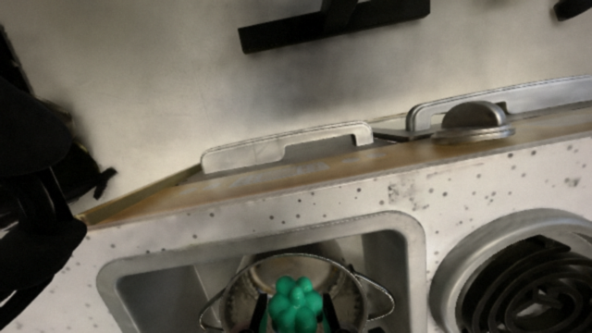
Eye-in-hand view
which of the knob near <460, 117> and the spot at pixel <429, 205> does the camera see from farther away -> The knob near <460, 117>, it's more distant.
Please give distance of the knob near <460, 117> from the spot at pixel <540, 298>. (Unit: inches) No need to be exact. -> It comes to 6 inches.
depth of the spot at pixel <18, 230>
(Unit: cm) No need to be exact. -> Somewhere near 5 centimetres.
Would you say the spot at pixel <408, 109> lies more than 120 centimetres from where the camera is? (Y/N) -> N.
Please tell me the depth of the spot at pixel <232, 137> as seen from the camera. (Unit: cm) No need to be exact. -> About 67 centimetres.
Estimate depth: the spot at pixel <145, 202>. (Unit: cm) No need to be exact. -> Its depth is about 18 centimetres.
